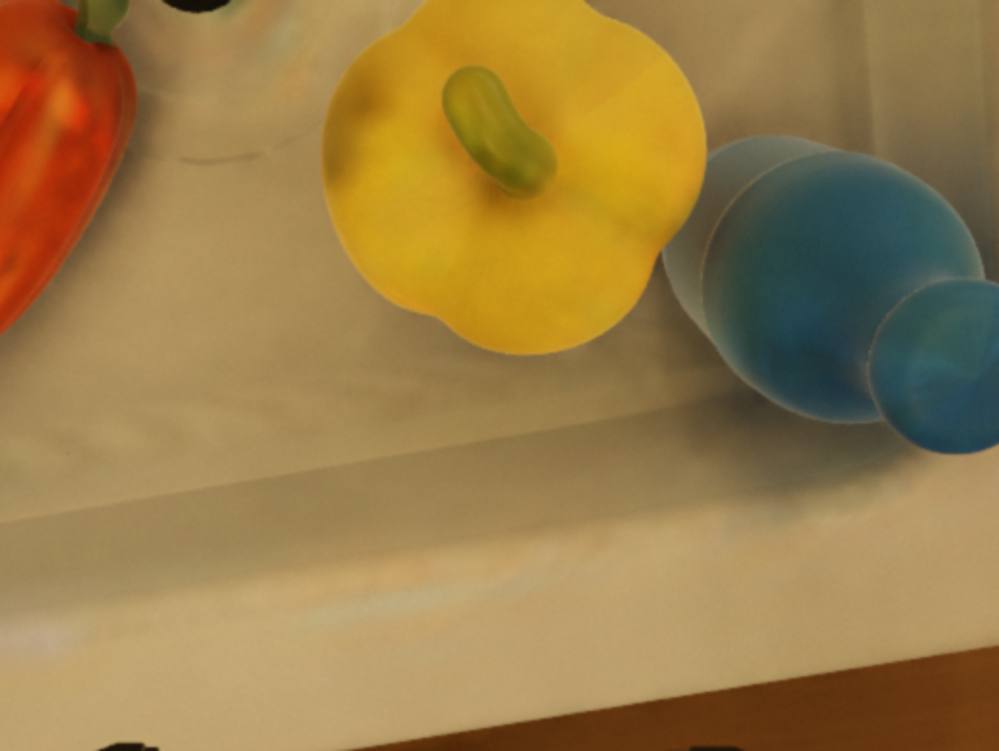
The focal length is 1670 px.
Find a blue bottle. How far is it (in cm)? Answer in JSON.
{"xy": [938, 341], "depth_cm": 16.4}
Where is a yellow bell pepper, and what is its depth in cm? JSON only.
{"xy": [521, 133], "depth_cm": 19.1}
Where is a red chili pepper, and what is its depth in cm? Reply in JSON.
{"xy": [12, 179], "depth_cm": 23.6}
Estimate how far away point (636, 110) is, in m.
0.201
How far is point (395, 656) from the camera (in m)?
0.226
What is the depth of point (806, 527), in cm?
22.1
